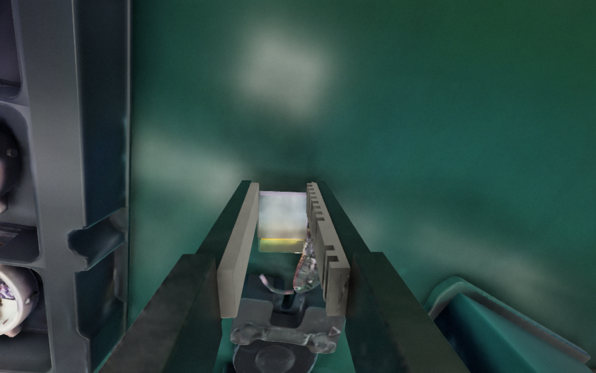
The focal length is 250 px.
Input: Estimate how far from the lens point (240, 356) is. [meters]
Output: around 0.129 m
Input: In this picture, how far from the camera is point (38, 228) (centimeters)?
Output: around 8.6 cm
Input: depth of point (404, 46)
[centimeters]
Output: around 9.5 cm
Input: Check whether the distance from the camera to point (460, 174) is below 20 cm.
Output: yes
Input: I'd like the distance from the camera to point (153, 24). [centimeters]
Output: around 8.8 cm
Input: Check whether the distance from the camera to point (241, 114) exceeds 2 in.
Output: yes
